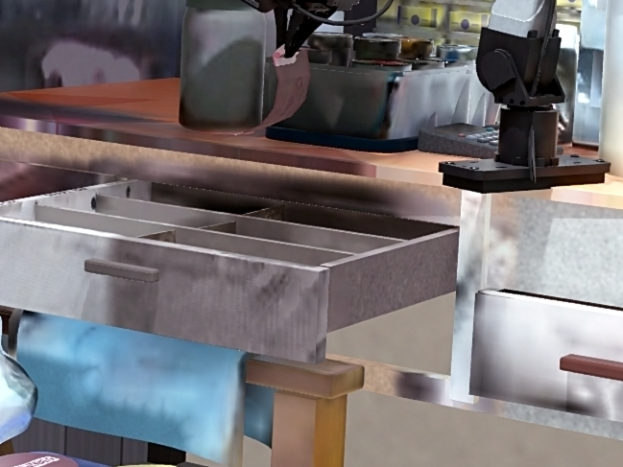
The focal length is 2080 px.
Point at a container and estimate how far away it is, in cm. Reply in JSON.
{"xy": [206, 45], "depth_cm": 249.4}
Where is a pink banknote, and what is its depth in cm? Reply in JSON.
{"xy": [288, 81], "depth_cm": 240.6}
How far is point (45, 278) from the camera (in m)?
2.223
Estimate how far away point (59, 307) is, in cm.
221.8
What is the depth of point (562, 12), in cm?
263.3
